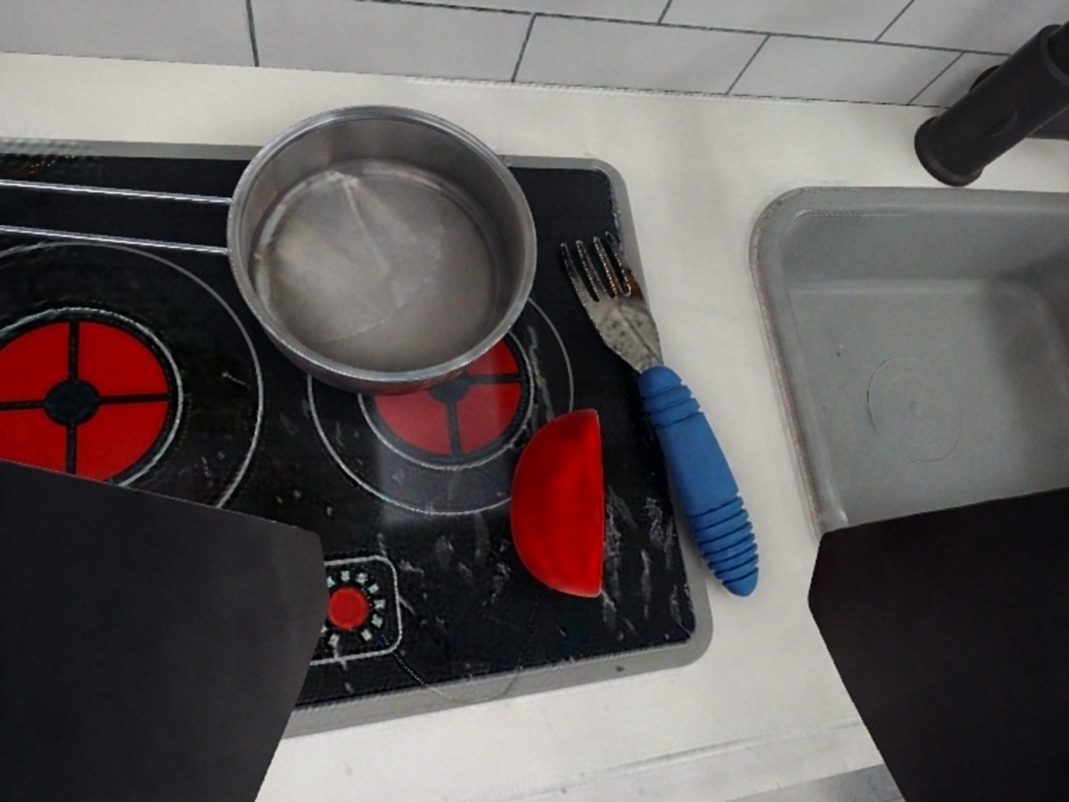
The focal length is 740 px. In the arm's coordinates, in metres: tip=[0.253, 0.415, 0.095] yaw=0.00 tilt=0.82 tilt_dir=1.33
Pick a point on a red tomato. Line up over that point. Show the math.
Red tomato: pixel (560, 496)
Where the gripper would land: (427, 606)
Error right in the picture ≈ 0.030 m
Error up in the picture ≈ 0.028 m
Picture right, in the arm's axes = (cos(yaw), sin(yaw)) = (cos(0.00), sin(0.00)) = (1.000, 0.000)
Picture up, in the arm's axes = (-sin(yaw), cos(yaw)) = (0.000, 1.000)
Move = error right × picture right + error up × picture up = 0.030 × (1.000, 0.000) + 0.028 × (0.000, 1.000) = (0.030, 0.028) m
Goal = tip + move = (0.253, 0.415) + (0.030, 0.028) = (0.283, 0.443) m
Distance to move = √(0.030² + 0.028²) = 0.041 m
Lined up before the move (within 0.02 m)? 0.041 ≥ 0.02, so no
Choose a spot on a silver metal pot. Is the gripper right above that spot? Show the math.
Silver metal pot: pixel (394, 222)
Where the gripper would land: (427, 606)
Error right in the picture ≈ -0.019 m
Error up in the picture ≈ 0.133 m
Picture right, in the arm's axes = (cos(yaw), sin(yaw)) = (cos(0.00), sin(0.00)) = (1.000, 0.000)
Picture up, in the arm's axes = (-sin(yaw), cos(yaw)) = (0.000, 1.000)
Move = error right × picture right + error up × picture up = -0.019 × (1.000, 0.000) + 0.133 × (0.000, 1.000) = (-0.019, 0.133) m
Goal = tip + move = (0.253, 0.415) + (-0.019, 0.133) = (0.234, 0.548) m
Distance to move = √((-0.019)² + 0.133²) = 0.134 m
Lined up (within 0.02 m)? 0.134 ≥ 0.02, so no
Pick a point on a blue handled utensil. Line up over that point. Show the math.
Blue handled utensil: pixel (689, 447)
Where the gripper would land: (427, 606)
Error right in the picture ≈ 0.086 m
Error up in the picture ≈ 0.053 m
Picture right, in the arm's axes = (cos(yaw), sin(yaw)) = (cos(0.00), sin(0.00)) = (1.000, 0.000)
Picture up, in the arm's axes = (-sin(yaw), cos(yaw)) = (0.000, 1.000)
Move = error right × picture right + error up × picture up = 0.086 × (1.000, 0.000) + 0.053 × (0.000, 1.000) = (0.086, 0.053) m
Goal = tip + move = (0.253, 0.415) + (0.086, 0.053) = (0.339, 0.468) m
Distance to move = √(0.086² + 0.053²) = 0.101 m
Lined up before the move (within 0.02 m)? 0.101 ≥ 0.02, so no
